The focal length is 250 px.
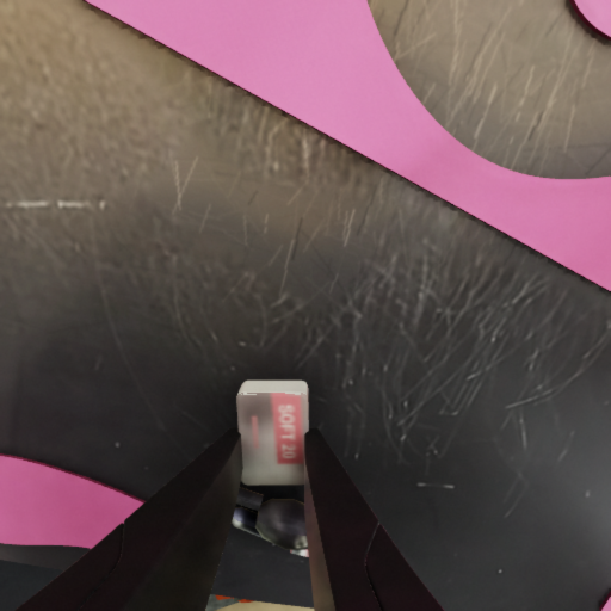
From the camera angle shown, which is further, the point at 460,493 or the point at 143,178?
the point at 460,493

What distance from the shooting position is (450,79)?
7.2cm

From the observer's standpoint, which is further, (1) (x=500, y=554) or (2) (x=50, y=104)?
(1) (x=500, y=554)

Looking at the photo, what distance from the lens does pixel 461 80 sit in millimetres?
72

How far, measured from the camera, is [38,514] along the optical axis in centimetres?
10.4

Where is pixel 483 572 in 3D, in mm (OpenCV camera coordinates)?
(82, 122, 115)

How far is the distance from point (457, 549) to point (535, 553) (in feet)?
0.117

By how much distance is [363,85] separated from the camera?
71 mm

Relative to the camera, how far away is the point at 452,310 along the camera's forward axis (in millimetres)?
88

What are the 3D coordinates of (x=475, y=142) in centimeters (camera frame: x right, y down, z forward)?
(5.2, -4.9, 7.6)

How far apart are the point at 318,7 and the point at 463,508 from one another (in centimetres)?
18.3

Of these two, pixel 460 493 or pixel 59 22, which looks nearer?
pixel 59 22

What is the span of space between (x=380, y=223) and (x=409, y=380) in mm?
58

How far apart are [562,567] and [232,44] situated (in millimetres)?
241

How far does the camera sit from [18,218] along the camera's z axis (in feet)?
0.268

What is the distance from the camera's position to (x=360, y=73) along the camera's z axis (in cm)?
7.1

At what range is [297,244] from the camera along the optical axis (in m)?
0.083
